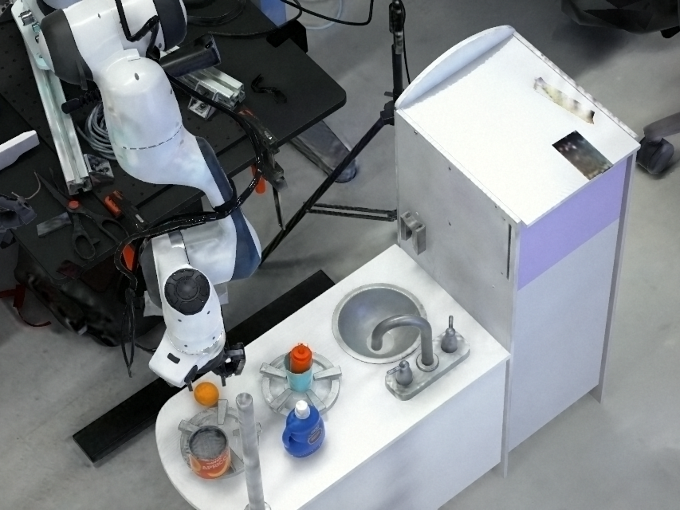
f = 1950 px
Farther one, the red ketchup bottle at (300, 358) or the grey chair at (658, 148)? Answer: The grey chair.
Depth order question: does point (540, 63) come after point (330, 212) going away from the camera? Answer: No.
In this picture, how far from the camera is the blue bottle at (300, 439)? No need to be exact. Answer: 3.1 metres.
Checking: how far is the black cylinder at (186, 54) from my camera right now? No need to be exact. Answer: 3.2 metres.
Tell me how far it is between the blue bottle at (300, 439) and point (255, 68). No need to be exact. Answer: 0.7 metres.
